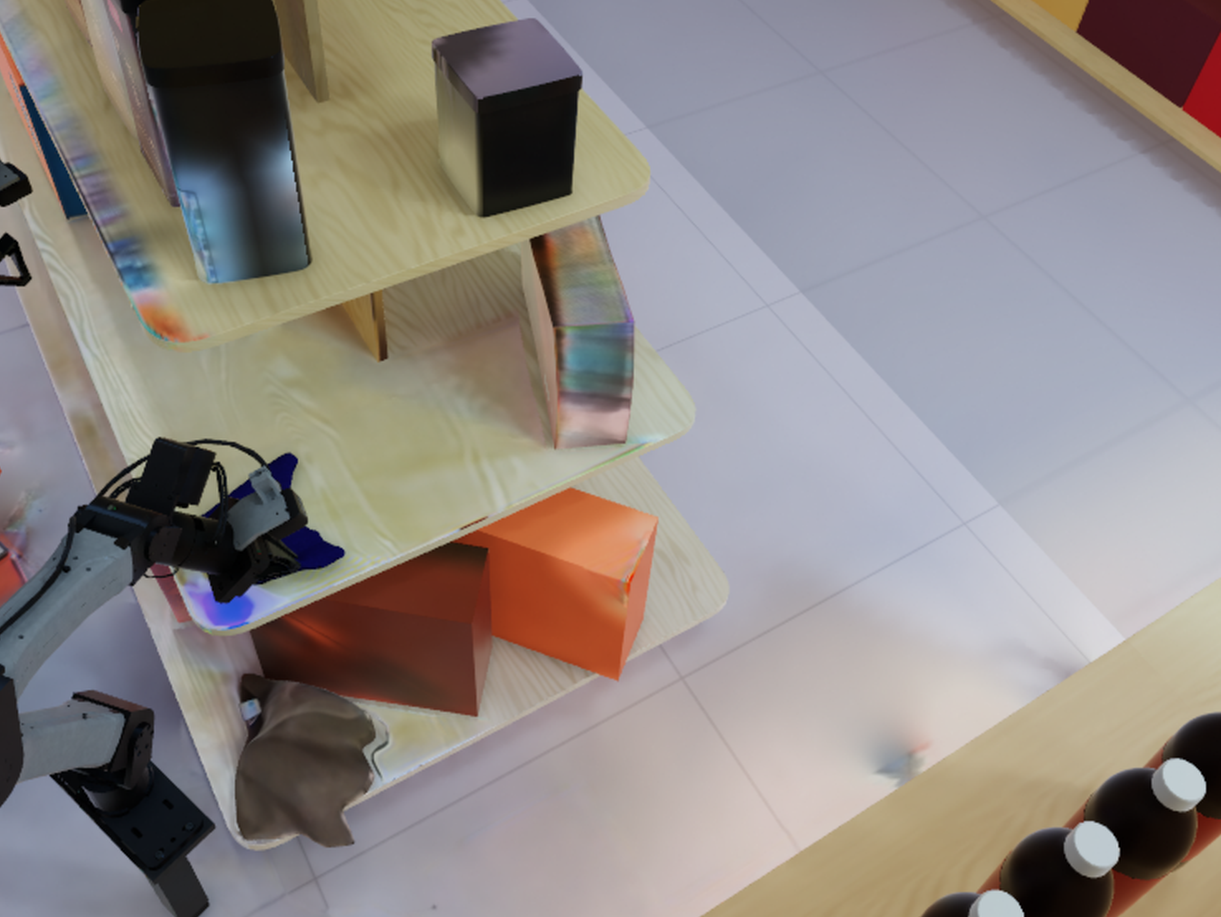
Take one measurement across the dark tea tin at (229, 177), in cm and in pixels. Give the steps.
True span: about 11.5 cm
Endpoints: (175, 186), (299, 166)
Span in pixels = sqrt((299 - 175)^2 + (186 - 166)^2) = 126 px
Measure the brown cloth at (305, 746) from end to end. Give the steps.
True span: about 18.9 cm
Endpoints: (301, 833), (308, 685)
Span in pixels = sqrt((308 - 301)^2 + (833 - 685)^2) = 148 px
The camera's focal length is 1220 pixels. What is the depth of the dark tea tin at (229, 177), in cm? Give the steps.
Distance from the camera = focal length * true span / span in pixels = 1220 * 11.5 / 126 = 111.3 cm
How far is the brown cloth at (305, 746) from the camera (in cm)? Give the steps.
Distance from the camera = focal length * true span / span in pixels = 1220 * 18.9 / 148 = 155.8 cm
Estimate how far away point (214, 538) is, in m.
1.267
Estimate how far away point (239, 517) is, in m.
1.319
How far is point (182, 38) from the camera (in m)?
1.084
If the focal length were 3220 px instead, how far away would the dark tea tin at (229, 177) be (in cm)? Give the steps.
Distance from the camera = focal length * true span / span in pixels = 3220 * 11.5 / 126 = 293.9 cm
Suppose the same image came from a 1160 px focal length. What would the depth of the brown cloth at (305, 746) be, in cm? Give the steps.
Distance from the camera = focal length * true span / span in pixels = 1160 * 18.9 / 148 = 148.1 cm
